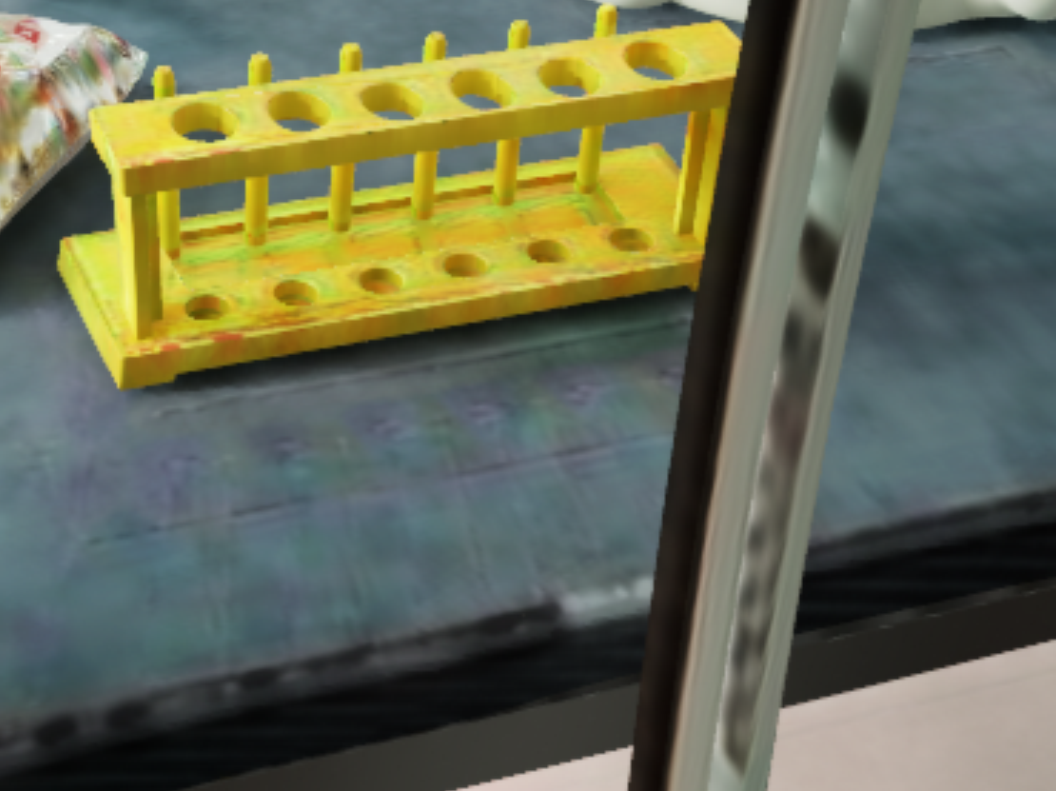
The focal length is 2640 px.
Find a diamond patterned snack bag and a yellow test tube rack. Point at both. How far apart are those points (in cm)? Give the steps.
Diamond patterned snack bag: pixel (15, 109), depth: about 94.8 cm
Yellow test tube rack: pixel (298, 272), depth: about 92.7 cm
Offset across the image: about 11.8 cm
Depth offset = 94.8 - 92.7 = 2.1 cm
Straight-line distance = sqrt(offset across the image^2 + depth offset^2) = sqrt(11.8^2 + 2.1^2) = 12.0 cm
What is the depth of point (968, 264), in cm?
96.5
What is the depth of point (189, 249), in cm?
93.6
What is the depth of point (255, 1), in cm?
109.9
